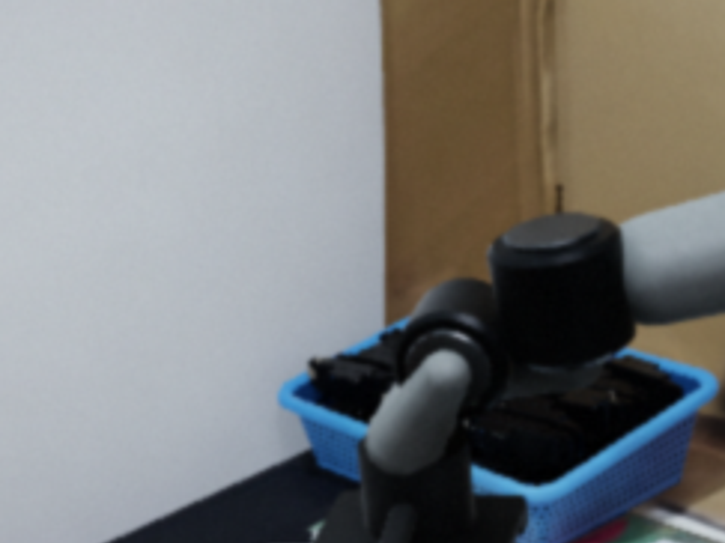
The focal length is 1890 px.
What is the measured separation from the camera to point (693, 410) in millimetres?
1262

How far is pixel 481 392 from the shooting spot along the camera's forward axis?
907 mm

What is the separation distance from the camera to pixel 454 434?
3.165ft

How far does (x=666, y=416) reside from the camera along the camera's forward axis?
1.248 meters

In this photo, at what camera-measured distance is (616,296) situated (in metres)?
0.887

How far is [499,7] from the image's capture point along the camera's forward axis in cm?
143.5

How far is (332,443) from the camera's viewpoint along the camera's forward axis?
134.5 centimetres

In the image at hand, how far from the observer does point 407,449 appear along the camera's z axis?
36.32 inches

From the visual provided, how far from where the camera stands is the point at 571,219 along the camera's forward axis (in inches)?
35.71
